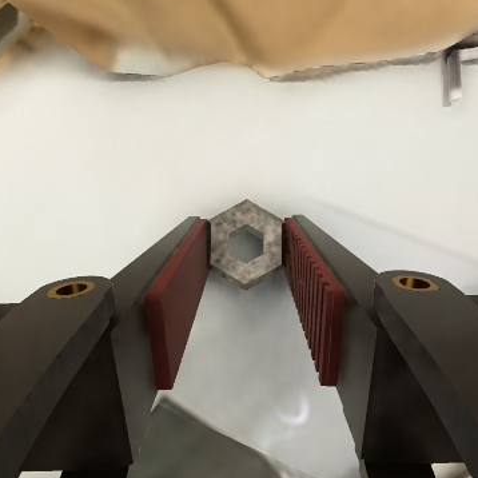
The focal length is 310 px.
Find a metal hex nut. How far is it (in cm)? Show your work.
Position in the image: (246, 274)
Edges: (247, 199), (247, 290)
Size in pixels = 290 - 199 = 91 px
Physical size: about 3.4 cm
Depth = focal length * physical size / size in pixels = 310 * 3.4 / 91 = 11.6 cm
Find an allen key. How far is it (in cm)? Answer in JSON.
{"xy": [461, 54], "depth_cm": 13.1}
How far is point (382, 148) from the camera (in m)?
0.13
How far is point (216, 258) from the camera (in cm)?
11.4
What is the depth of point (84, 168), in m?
0.13
